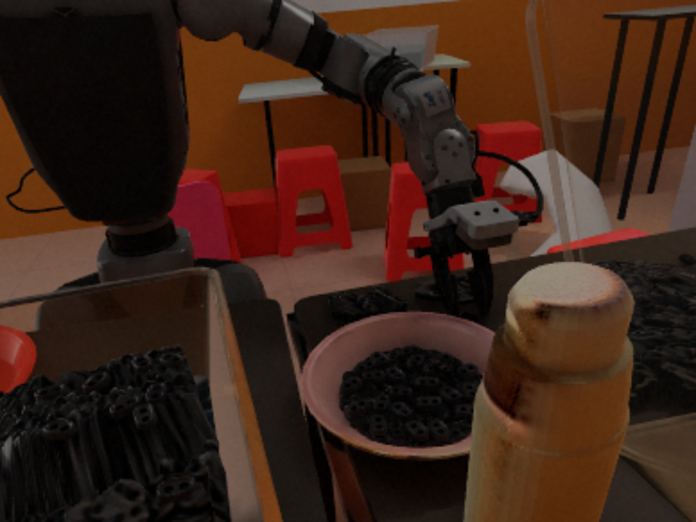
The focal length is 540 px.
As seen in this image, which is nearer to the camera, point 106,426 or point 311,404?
point 106,426

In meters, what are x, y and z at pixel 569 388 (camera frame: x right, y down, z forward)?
(0.084, 0.049, 0.205)

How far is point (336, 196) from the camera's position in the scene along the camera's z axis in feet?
8.041

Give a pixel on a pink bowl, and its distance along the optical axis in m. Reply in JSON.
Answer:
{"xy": [400, 334], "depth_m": 0.544}

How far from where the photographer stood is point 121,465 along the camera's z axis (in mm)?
336

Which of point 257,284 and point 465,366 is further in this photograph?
point 257,284

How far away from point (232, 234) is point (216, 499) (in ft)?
6.963

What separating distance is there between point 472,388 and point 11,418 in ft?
1.180

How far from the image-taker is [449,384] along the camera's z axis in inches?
18.92

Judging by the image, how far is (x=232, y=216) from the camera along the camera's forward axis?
95.43 inches

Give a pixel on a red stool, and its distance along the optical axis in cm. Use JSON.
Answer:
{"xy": [323, 162], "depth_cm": 239.0}

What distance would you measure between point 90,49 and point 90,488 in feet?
1.464

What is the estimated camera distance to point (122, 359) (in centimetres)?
41.0

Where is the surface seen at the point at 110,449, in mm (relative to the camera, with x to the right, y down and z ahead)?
(-156, 125, 340)

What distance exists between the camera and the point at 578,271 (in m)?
0.223

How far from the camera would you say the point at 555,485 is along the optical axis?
223mm

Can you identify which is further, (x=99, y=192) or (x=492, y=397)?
(x=99, y=192)

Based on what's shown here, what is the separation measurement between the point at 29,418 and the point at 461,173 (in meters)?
0.446

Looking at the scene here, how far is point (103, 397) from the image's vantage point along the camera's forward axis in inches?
14.45
